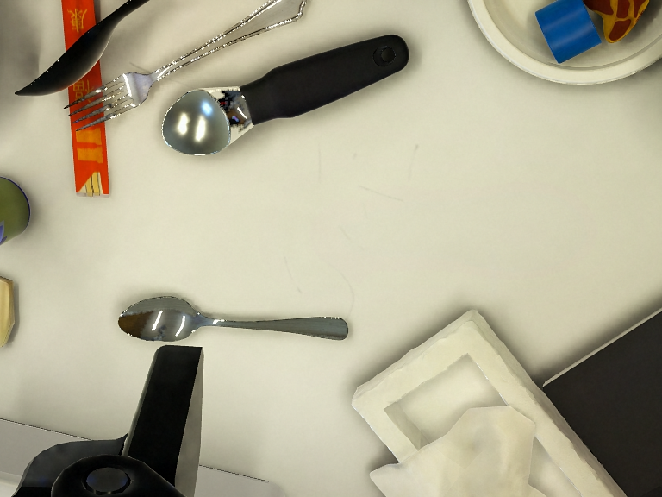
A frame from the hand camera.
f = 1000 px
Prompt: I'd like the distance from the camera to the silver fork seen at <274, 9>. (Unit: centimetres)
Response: 68.7

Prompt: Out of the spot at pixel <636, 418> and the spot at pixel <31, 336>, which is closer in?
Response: spot at pixel <636, 418>

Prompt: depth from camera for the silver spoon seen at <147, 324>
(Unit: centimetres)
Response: 77.3

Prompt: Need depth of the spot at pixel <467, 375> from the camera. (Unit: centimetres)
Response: 72.7

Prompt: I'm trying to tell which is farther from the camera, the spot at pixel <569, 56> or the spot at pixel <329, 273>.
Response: spot at pixel <329, 273>

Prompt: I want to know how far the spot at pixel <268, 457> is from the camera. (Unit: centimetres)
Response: 79.7

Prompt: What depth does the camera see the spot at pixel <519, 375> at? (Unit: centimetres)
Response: 70.8

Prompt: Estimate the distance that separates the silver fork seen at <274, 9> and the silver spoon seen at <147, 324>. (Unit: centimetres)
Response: 26.0

